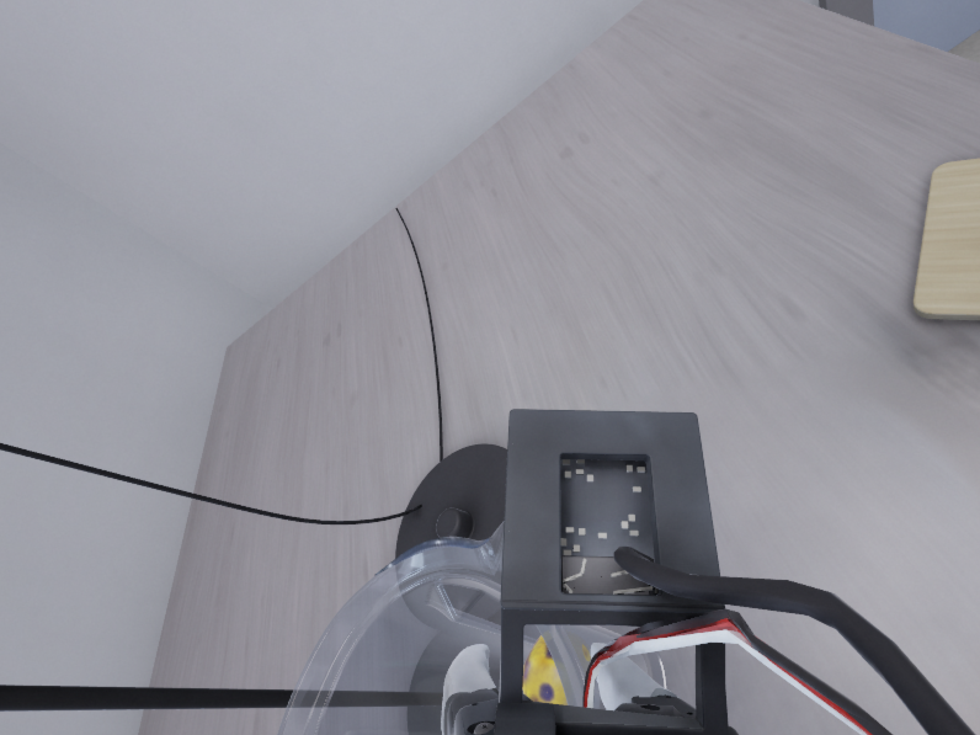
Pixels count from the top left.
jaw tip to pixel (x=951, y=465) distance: 29.6 cm
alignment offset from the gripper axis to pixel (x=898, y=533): Right 22.4 cm, up 0.6 cm
